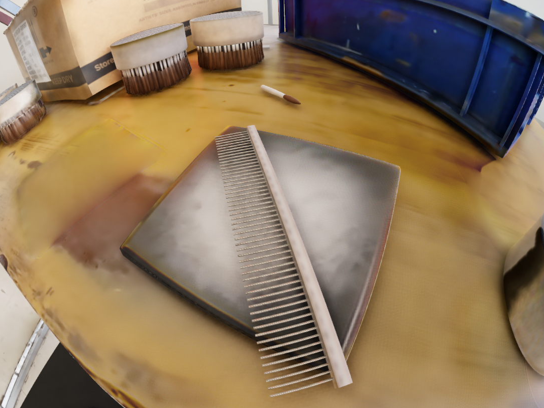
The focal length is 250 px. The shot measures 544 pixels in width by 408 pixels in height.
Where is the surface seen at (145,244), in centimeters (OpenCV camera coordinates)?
(-5.6, 1.8, 10.2)

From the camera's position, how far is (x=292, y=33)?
0.330 metres

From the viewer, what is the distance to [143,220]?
0.112 metres

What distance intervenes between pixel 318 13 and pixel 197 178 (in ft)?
0.960

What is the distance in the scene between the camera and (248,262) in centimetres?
9.1

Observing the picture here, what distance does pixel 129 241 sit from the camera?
0.104 m

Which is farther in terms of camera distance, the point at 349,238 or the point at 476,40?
the point at 476,40

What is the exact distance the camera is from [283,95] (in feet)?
0.627

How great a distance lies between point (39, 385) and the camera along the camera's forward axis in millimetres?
325

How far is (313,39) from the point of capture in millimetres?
299

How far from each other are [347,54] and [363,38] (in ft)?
0.099

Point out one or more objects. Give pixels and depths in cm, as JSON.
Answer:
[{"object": "blue crate", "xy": [463, 63], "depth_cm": 14.6}, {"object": "metal comb", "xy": [312, 289], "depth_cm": 7.6}]

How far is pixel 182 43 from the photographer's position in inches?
8.32

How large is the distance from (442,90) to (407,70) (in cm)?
4.3

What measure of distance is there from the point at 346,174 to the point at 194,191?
73mm

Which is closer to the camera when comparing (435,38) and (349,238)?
(349,238)

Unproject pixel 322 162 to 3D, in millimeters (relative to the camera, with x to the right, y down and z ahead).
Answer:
(25, -20, 121)

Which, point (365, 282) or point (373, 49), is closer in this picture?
point (365, 282)
